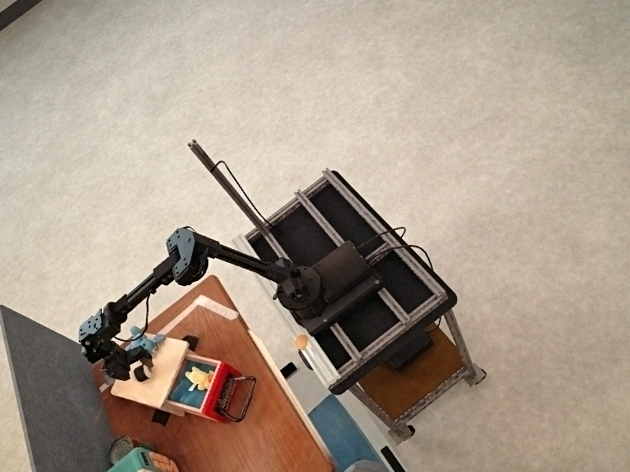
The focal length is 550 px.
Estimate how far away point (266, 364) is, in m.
1.227
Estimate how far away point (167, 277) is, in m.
0.985
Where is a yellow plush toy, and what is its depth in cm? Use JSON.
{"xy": [203, 378], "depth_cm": 117.7}
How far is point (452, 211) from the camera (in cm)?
202.1
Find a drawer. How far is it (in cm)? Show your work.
Position in the image: (221, 378)
Edge pixels: (202, 416), (223, 362)
Span in the image = √((223 − 202)² + (416 − 362)²) = 58 px
Physical span ≈ 12.3 cm
Distance from the camera = focal length × physical span / span in the image = 550 × 12.3 / 58 = 116.6 cm
